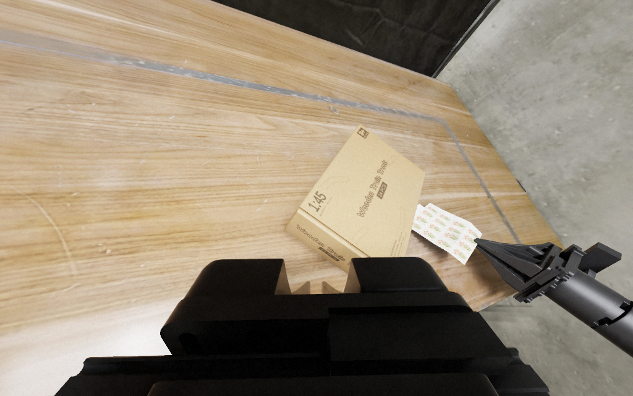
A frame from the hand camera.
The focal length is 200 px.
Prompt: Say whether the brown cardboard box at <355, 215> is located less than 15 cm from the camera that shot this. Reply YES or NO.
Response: NO

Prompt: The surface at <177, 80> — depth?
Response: 31.7 cm

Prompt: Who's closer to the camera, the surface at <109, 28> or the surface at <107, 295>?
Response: the surface at <107, 295>

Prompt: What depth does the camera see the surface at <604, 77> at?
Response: 49.8 cm

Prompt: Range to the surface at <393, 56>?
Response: 70.0 cm

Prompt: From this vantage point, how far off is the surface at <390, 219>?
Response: 25.8 cm

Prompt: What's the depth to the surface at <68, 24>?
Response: 28.9 cm

